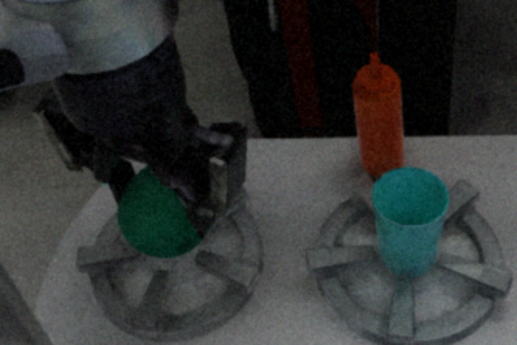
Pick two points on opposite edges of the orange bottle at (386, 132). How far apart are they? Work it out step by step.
Actual size ≈ 3.5 cm
Edge pixels: (357, 134), (403, 132)
Apparent size = √((403 - 357)² + (134 - 132)²) = 46 px
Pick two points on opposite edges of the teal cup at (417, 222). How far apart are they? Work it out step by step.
Actual size ≈ 4.3 cm
Edge pixels: (374, 215), (442, 227)
Apparent size = √((442 - 374)² + (227 - 215)²) = 69 px
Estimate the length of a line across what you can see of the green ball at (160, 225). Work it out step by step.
Actual size ≈ 6.0 cm
Edge pixels: (124, 191), (187, 251)
Apparent size = √((187 - 124)² + (251 - 191)²) = 87 px
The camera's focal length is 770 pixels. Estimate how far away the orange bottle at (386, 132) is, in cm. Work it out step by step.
Depth = focal length × actual size / apparent size = 770 × 3.5 / 46 = 58.6 cm
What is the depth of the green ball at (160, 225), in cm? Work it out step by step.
Depth = focal length × actual size / apparent size = 770 × 6.0 / 87 = 53.1 cm
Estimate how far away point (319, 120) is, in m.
1.167
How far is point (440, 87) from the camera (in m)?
0.854
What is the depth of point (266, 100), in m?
1.170
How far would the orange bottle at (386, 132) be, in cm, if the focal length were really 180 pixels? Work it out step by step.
Depth = focal length × actual size / apparent size = 180 × 3.5 / 46 = 13.7 cm
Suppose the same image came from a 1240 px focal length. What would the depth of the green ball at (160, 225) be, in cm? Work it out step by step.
Depth = focal length × actual size / apparent size = 1240 × 6.0 / 87 = 85.5 cm
